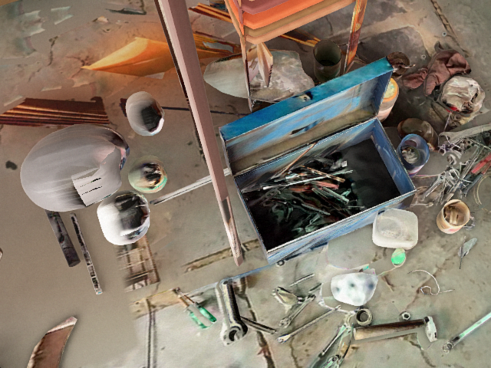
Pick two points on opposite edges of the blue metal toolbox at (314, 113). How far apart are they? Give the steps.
Actual size: about 55.1 cm
Edges: (224, 152), (388, 82)
Size in pixels = sqrt((388 - 224)^2 + (152 - 82)^2) = 178 px
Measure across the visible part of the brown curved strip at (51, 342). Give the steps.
Actual size: about 8.2 cm
Edges: (41, 339), (64, 347)
Size in pixels = sqrt((64 - 41)^2 + (347 - 339)^2) = 24 px
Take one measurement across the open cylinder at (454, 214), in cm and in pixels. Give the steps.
Actual size: about 12.0 cm
Edges: (440, 229), (465, 204)
Size in pixels = sqrt((465 - 440)^2 + (229 - 204)^2) = 35 px
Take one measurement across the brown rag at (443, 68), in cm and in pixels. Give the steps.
Actual size: about 23.5 cm
Edges: (408, 87), (464, 58)
Size in pixels = sqrt((464 - 408)^2 + (87 - 58)^2) = 63 px
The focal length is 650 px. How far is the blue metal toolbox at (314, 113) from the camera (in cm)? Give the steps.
Depth = focal length * actual size / size in pixels = 650 * 55.1 / 178 = 201.2 cm
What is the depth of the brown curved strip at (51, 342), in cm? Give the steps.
Depth = focal length * actual size / size in pixels = 650 * 8.2 / 24 = 222.1 cm
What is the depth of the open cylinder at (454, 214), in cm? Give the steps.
Depth = focal length * actual size / size in pixels = 650 * 12.0 / 35 = 222.9 cm
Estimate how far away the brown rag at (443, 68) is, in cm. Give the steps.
Depth = focal length * actual size / size in pixels = 650 * 23.5 / 63 = 242.5 cm
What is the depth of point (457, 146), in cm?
226.8
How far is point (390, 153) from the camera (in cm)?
216.5
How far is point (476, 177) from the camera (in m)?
2.258
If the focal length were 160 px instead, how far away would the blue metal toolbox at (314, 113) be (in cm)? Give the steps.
Depth = focal length * actual size / size in pixels = 160 * 55.1 / 178 = 49.5 cm
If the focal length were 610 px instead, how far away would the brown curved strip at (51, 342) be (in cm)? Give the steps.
Depth = focal length * actual size / size in pixels = 610 * 8.2 / 24 = 208.4 cm
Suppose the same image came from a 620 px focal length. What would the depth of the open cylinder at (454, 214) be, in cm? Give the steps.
Depth = focal length * actual size / size in pixels = 620 * 12.0 / 35 = 212.6 cm
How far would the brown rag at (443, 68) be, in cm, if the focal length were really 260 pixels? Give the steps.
Depth = focal length * actual size / size in pixels = 260 * 23.5 / 63 = 97.0 cm
